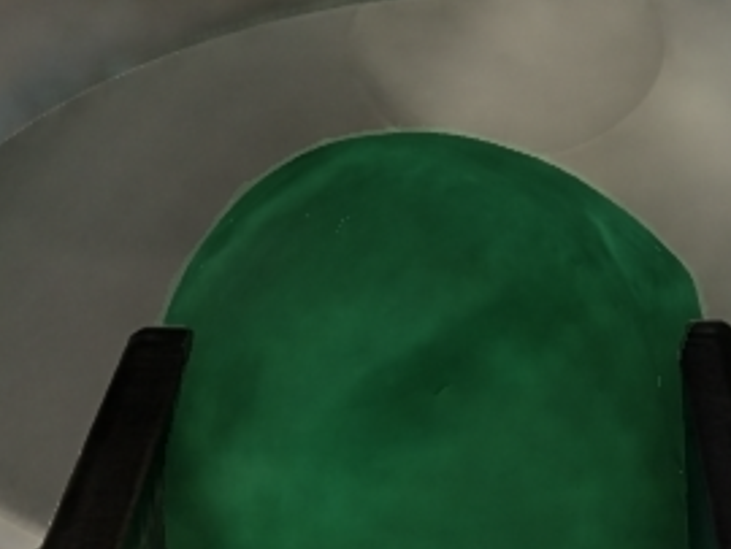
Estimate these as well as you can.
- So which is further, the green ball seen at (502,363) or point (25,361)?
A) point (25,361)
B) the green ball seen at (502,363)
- A) point (25,361)
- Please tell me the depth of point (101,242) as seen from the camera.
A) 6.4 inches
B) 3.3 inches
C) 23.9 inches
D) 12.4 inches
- A) 6.4 inches
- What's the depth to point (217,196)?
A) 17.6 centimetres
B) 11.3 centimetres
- A) 17.6 centimetres
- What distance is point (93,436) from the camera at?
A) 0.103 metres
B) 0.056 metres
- A) 0.103 metres
